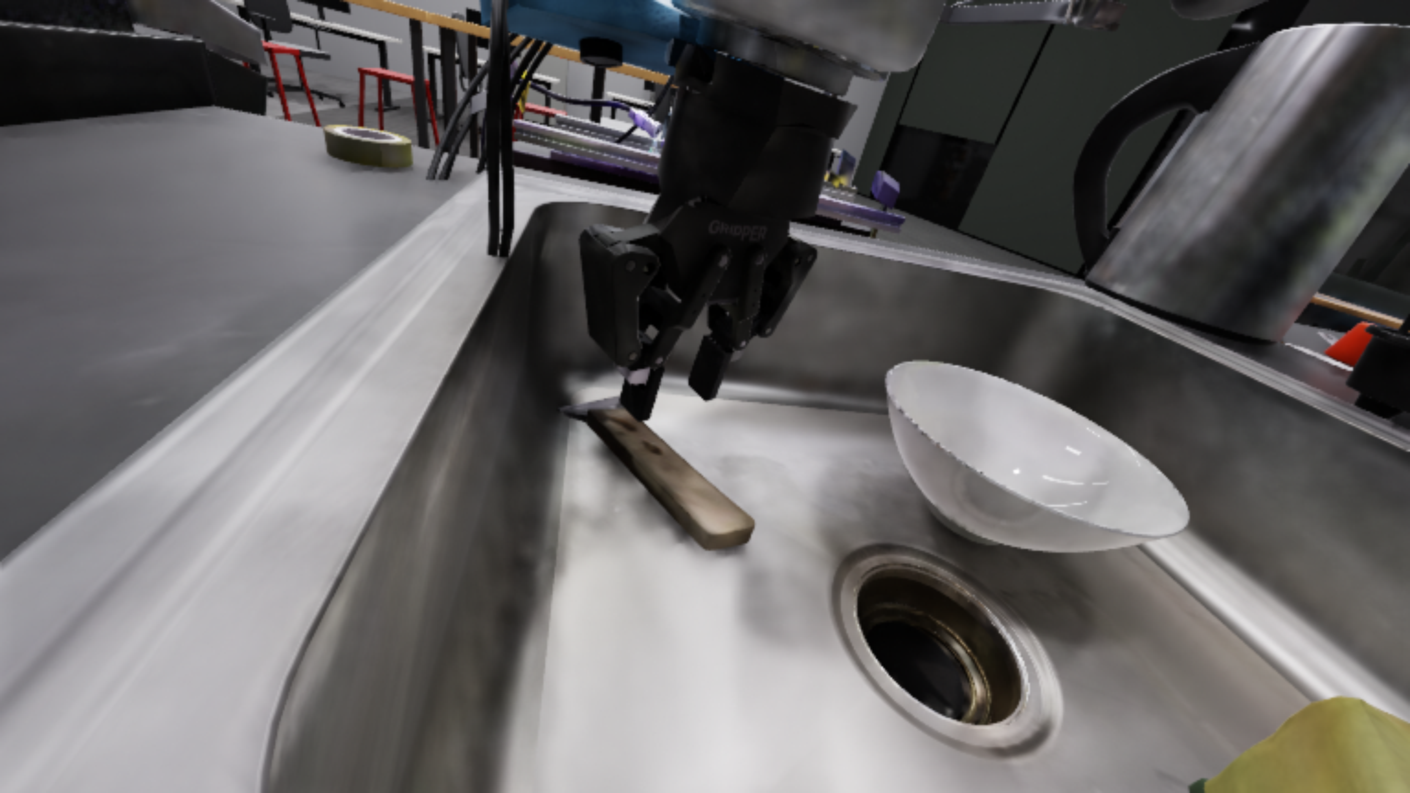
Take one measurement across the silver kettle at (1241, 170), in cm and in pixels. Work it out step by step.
Real span ≈ 24.8 cm
Edge pixels: (1241, 46), (1241, 343)
Span in pixels = 343 - 46 = 297 px
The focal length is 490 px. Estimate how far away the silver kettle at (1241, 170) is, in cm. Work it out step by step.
Distance from the camera = focal length * real span / span in pixels = 490 * 24.8 / 297 = 40.9 cm
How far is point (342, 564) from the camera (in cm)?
8.0
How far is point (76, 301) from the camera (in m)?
0.126
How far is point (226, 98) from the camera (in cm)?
35.8
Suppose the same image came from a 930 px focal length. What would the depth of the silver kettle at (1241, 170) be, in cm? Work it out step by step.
Distance from the camera = focal length * real span / span in pixels = 930 * 24.8 / 297 = 77.7 cm
